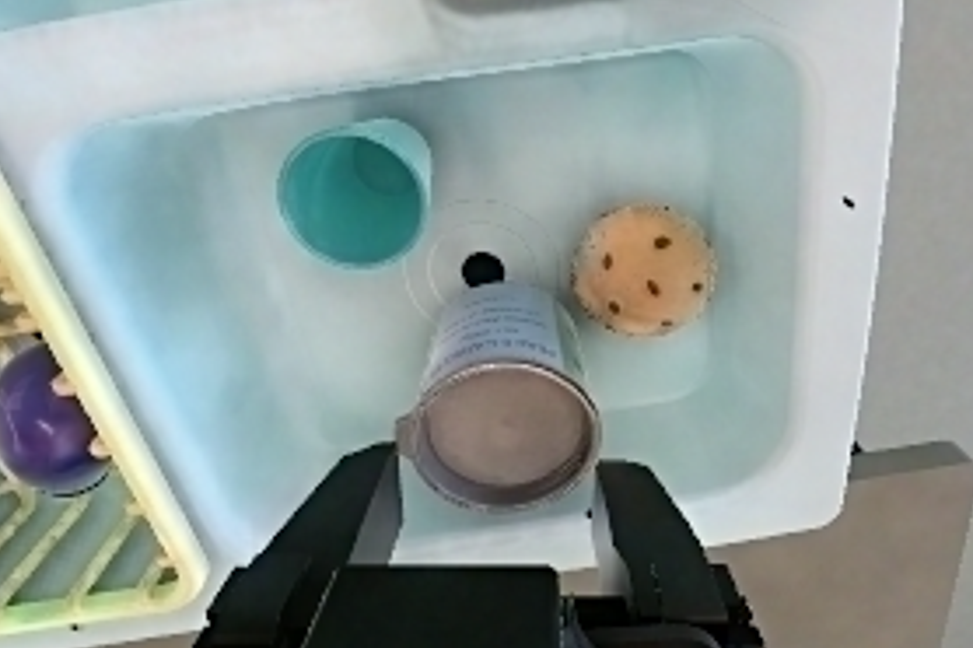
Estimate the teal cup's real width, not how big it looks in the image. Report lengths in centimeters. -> Roughly 4.3 cm.
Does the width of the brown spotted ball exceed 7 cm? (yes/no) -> No.
